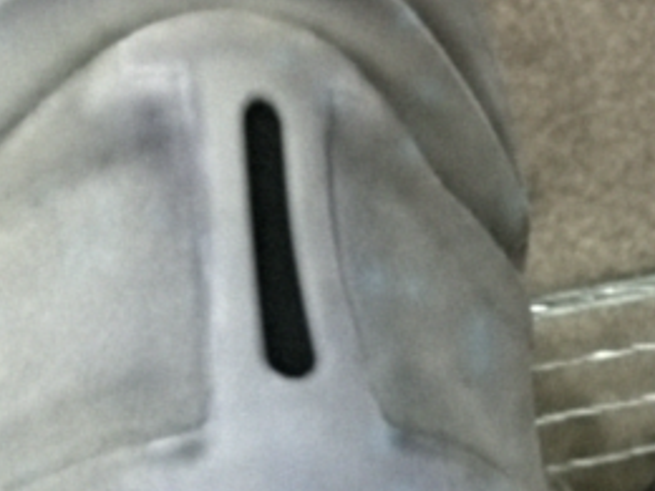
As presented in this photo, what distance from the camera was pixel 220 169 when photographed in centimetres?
14.7

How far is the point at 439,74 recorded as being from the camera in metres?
0.169

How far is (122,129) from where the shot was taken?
15.0 cm

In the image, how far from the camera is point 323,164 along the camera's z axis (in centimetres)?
14.9

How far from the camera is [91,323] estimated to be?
0.143 metres

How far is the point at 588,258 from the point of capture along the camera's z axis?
100.4 cm

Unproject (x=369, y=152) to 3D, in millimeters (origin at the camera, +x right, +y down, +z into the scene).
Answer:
(4, -9, 154)

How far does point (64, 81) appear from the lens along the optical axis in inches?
6.21

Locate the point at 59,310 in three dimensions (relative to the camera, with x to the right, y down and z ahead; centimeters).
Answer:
(-2.3, 0.6, 14.6)

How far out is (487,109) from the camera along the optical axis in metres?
0.180

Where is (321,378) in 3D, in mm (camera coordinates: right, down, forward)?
(0, 11, 133)

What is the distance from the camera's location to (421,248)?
0.157 meters
